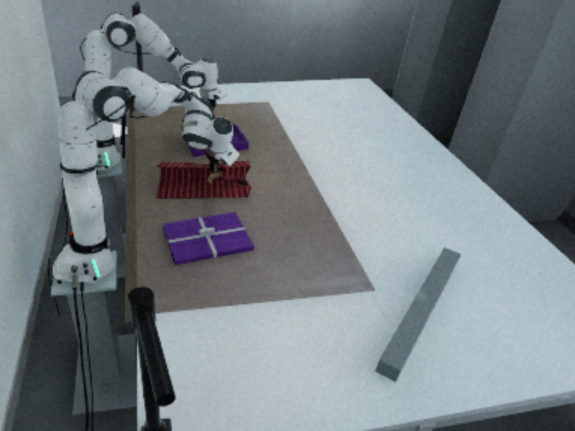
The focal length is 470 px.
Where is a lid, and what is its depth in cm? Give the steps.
Location: (222, 232)
Opposite edges: (168, 244), (245, 230)
Size in pixels = sqrt((245 - 168)^2 + (244 - 230)^2) = 78 px
Real size: about 29.6 cm
Depth = focal length * real size / size in pixels = 470 * 29.6 / 78 = 178.4 cm
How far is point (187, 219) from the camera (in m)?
1.89
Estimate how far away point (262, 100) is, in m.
2.86
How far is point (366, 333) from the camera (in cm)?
143.7
